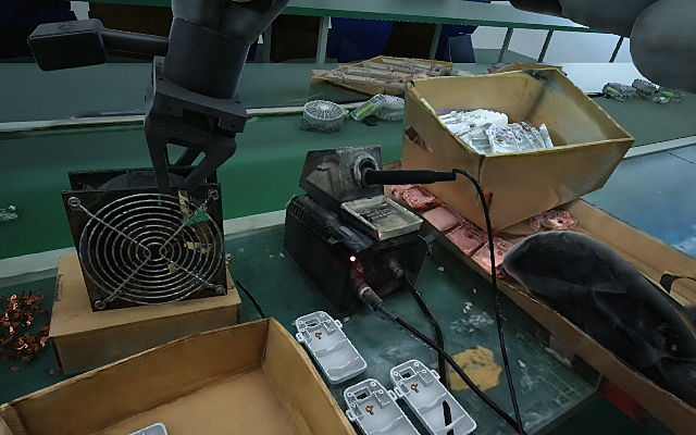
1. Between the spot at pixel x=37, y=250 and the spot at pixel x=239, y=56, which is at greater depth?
the spot at pixel x=37, y=250
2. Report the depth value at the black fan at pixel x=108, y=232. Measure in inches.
~15.5 inches
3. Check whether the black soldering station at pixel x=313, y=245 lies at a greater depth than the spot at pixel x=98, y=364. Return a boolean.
true
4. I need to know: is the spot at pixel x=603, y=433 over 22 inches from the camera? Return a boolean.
true
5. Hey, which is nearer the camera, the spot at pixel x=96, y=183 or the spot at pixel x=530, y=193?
the spot at pixel x=96, y=183
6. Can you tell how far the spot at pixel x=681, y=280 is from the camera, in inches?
~26.7 inches
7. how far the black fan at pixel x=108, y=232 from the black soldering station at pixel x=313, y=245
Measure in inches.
~8.8 inches
